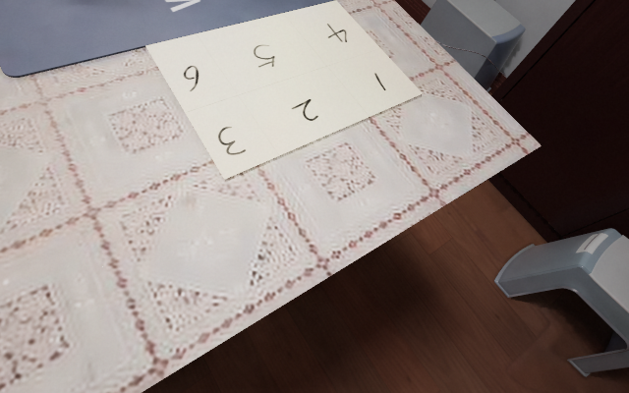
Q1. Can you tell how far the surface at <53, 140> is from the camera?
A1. 291 mm

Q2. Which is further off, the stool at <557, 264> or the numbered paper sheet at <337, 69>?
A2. the stool

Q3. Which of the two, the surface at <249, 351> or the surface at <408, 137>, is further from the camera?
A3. the surface at <249, 351>

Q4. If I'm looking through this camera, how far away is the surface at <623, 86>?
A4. 843 mm

